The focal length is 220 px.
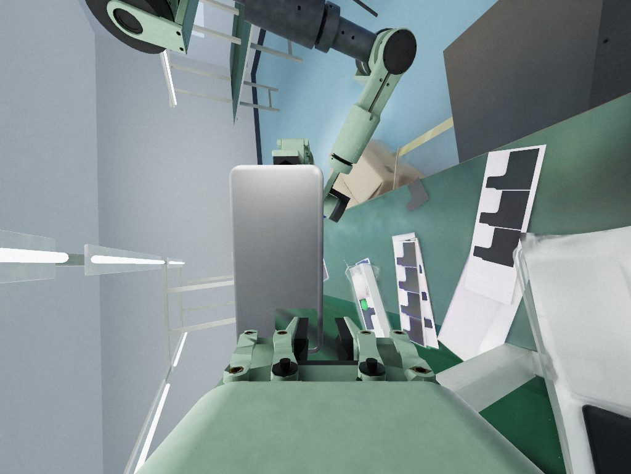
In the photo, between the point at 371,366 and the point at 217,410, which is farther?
the point at 371,366

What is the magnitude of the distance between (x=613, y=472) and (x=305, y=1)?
755mm

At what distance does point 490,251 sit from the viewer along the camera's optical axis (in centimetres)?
42.5

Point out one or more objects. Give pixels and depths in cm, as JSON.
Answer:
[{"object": "sticker strips", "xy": [406, 298], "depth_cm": 61.5}, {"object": "black phone case", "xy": [292, 199], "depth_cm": 19.1}, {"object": "blank white paper strip", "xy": [464, 311], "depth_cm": 47.8}]

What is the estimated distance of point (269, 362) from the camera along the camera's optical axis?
0.128 m

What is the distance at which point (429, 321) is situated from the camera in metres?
0.556

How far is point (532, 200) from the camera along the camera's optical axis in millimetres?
369

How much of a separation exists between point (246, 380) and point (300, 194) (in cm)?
13.8

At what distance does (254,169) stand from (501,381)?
45.7 cm

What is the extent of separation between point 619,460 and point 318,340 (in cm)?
40.3

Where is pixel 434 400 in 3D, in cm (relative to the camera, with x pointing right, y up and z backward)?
(3.4, -4.7, -6.5)

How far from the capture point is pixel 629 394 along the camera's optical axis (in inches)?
10.41

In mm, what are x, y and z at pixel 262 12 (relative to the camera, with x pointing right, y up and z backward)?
(-83, 350, -350)

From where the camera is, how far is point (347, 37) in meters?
0.395

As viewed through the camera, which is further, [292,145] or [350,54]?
[350,54]

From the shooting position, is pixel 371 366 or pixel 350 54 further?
pixel 350 54

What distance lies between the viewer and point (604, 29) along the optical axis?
56.7 centimetres

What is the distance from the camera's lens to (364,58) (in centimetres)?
42.5
